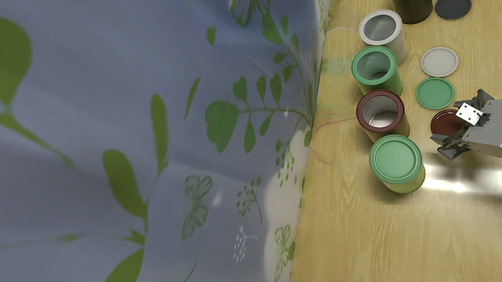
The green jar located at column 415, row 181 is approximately 102 mm in width.
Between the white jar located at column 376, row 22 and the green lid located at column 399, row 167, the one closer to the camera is the green lid.
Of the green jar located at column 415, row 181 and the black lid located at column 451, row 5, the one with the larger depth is the black lid.
